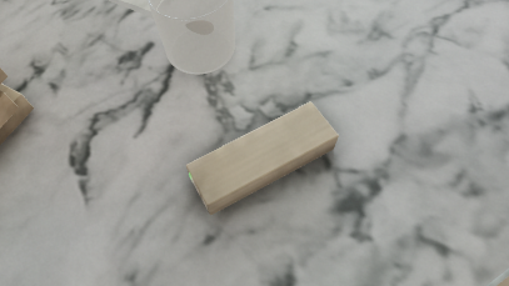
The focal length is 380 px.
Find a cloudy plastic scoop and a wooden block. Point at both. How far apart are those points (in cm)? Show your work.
Cloudy plastic scoop: at (184, 0), depth: about 24.0 cm
Wooden block: at (312, 140), depth: about 19.1 cm
Offset in the image plane: about 11.0 cm
Depth offset = 24.0 - 19.1 = 4.9 cm
Straight-line distance = sqrt(offset in the image plane^2 + depth offset^2) = sqrt(11.0^2 + 4.9^2) = 12.0 cm
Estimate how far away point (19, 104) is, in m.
0.224
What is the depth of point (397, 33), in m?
0.241
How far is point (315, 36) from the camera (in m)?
0.246
